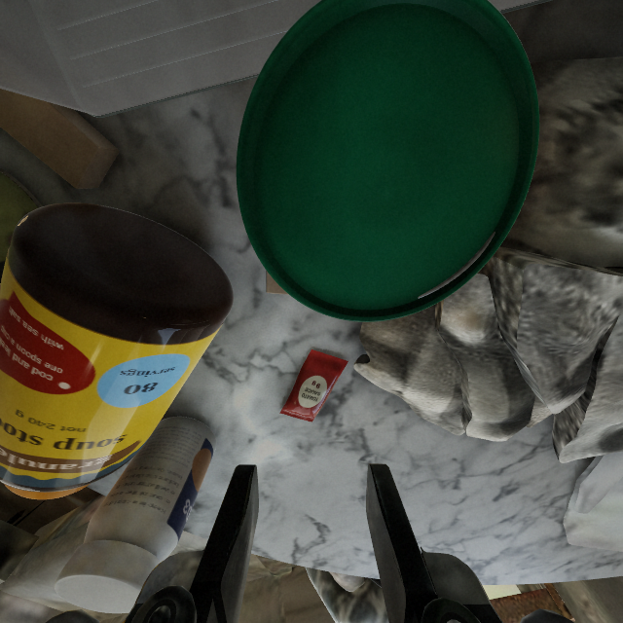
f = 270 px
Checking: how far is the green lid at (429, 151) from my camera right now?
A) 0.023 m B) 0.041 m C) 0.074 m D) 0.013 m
C) 0.074 m
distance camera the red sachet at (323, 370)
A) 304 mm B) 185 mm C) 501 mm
B) 185 mm
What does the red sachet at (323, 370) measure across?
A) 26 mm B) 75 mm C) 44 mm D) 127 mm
A) 26 mm
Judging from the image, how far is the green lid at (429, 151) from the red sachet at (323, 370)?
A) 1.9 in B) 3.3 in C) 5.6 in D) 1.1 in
C) 5.6 in
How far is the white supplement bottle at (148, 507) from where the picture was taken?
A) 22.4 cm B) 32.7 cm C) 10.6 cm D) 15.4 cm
D) 15.4 cm
